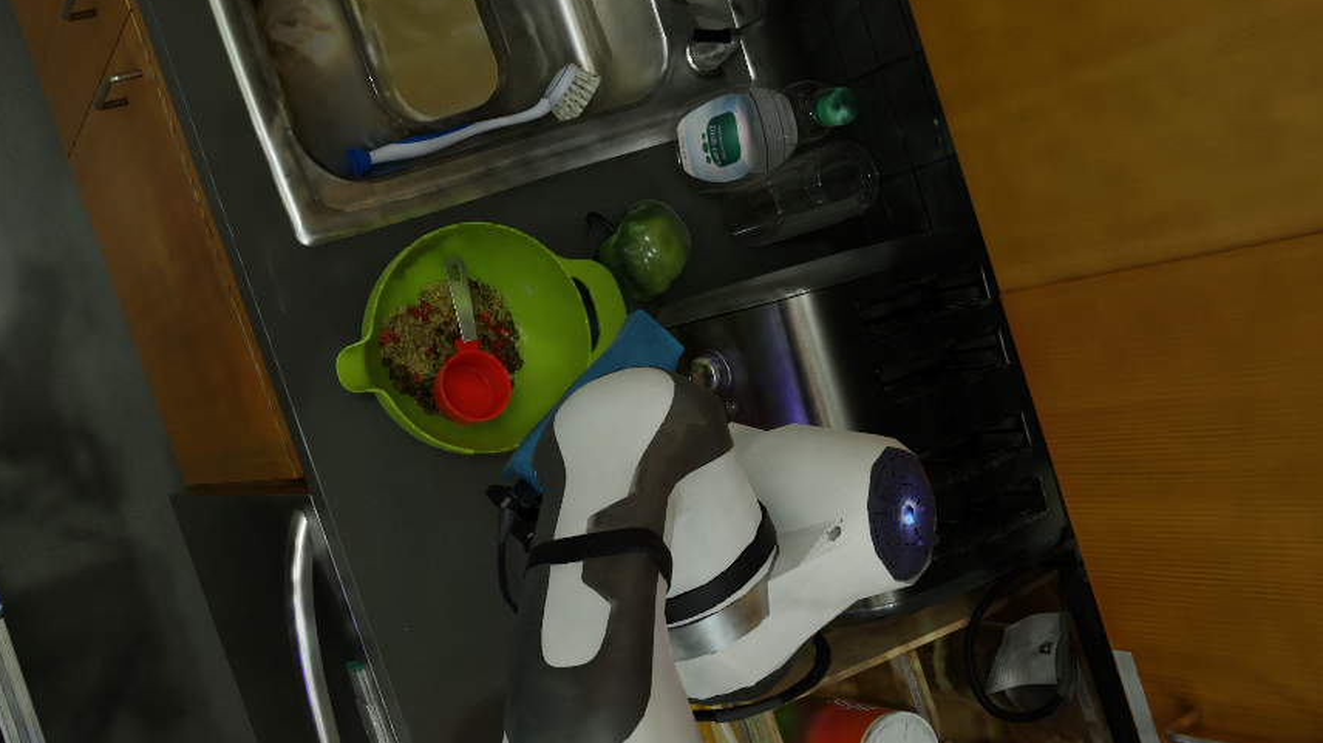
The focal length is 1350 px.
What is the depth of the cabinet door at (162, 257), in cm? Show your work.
Physical size ≈ 43.6 cm
Opposite edges: (100, 85), (243, 481)
Apparent size = √((243 - 100)² + (481 - 85)²) = 421 px
Distance = focal length × physical size / apparent size = 1350 × 43.6 / 421 = 139.8 cm
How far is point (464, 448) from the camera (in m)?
1.04
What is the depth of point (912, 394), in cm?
112.6
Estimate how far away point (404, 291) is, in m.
1.11
